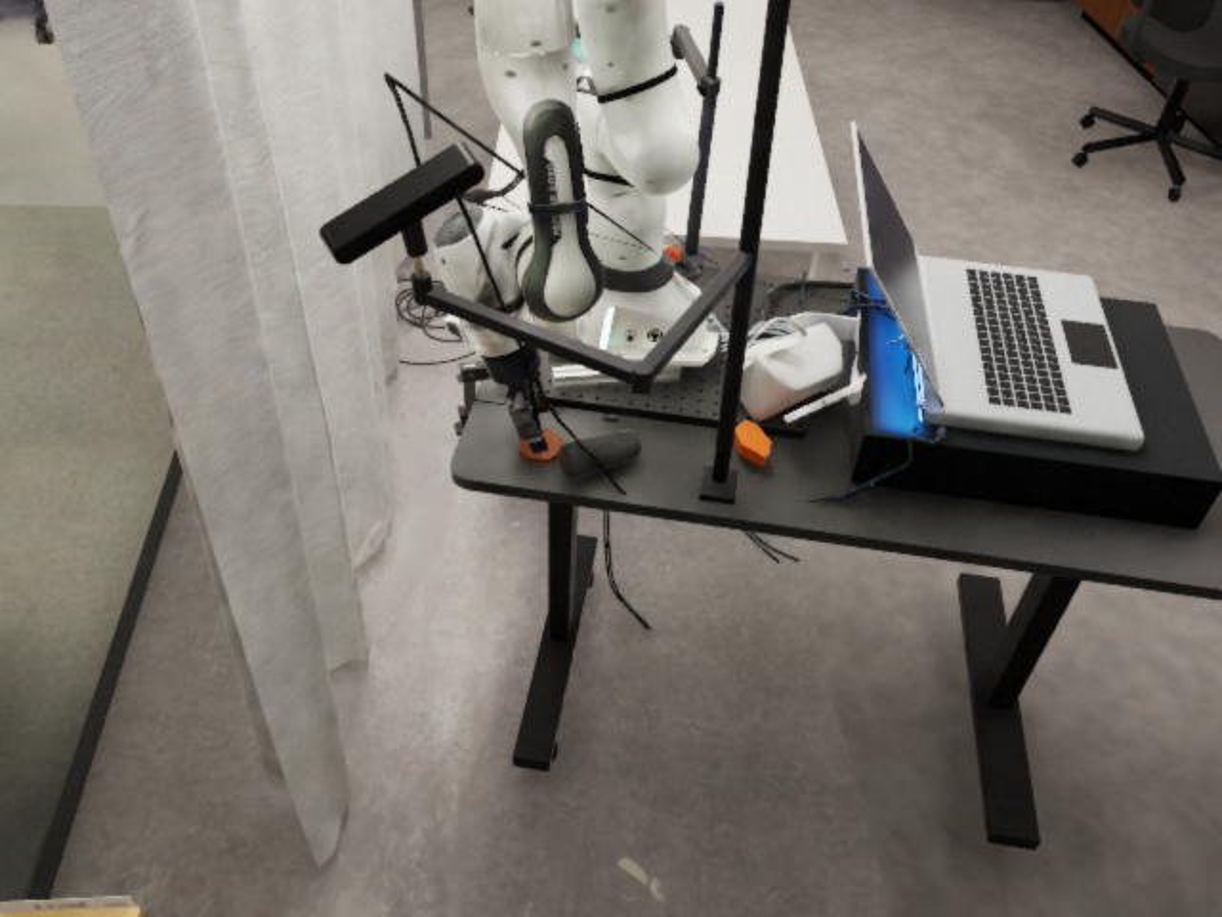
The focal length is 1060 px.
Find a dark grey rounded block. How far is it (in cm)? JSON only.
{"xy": [619, 453], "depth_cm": 148.2}
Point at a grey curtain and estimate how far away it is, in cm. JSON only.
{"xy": [197, 234], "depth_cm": 112.2}
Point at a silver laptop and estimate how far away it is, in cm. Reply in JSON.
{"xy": [1064, 388], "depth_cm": 149.5}
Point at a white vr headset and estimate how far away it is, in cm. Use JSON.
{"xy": [812, 337], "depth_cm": 157.5}
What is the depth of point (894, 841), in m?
2.030
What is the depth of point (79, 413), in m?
2.795
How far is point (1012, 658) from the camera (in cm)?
203.0
